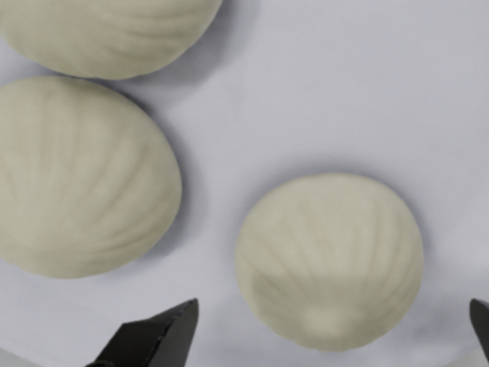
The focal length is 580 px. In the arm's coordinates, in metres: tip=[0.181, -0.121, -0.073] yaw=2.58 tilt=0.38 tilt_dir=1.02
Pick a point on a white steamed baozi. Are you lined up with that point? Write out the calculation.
White steamed baozi: at (319, 230)
Going straight down, the gripper lands at: (331, 268)
Offset right in the picture: about -0.004 m
Offset up in the picture: about 0.009 m
Picture right, in the arm's axes = (cos(yaw), sin(yaw)) = (cos(2.58), sin(2.58)) = (-0.846, 0.533)
Picture up, in the arm's axes = (-sin(yaw), cos(yaw)) = (-0.533, -0.846)
Move = offset right * picture right + offset up * picture up = -0.004 * (-0.846, 0.533) + 0.009 * (-0.533, -0.846) = (-0.001, -0.010) m
Target = tip + move = (0.181, -0.121) + (-0.001, -0.010) = (0.180, -0.131) m
Distance to move = sqrt((-0.001)^2 + (-0.010)^2) = 0.010 m
Lined up (within 0.02 m)? 0.010 < 0.02, so yes
